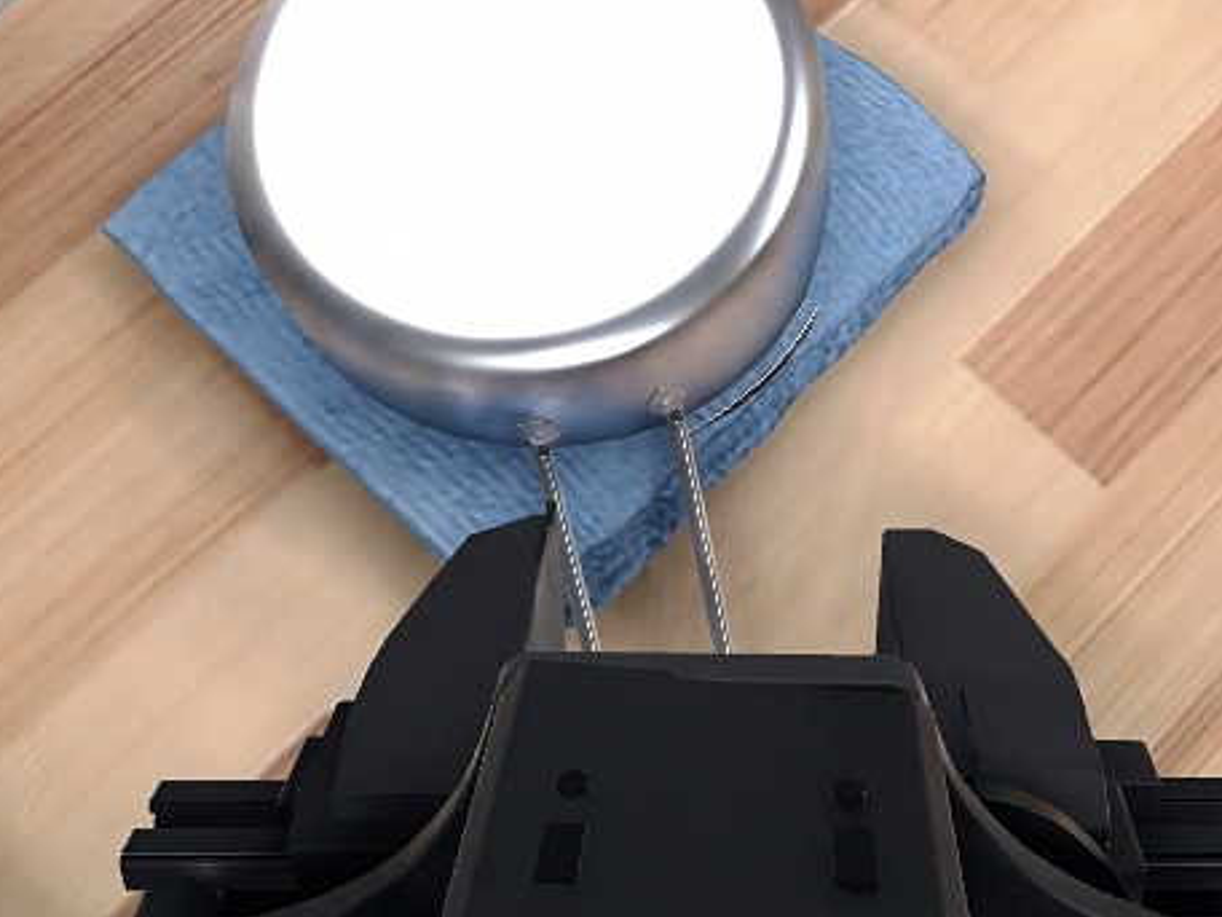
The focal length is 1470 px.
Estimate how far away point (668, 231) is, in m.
0.207
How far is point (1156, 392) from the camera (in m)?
0.234
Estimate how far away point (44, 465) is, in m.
0.239
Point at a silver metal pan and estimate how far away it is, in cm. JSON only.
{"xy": [518, 178], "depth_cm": 21.1}
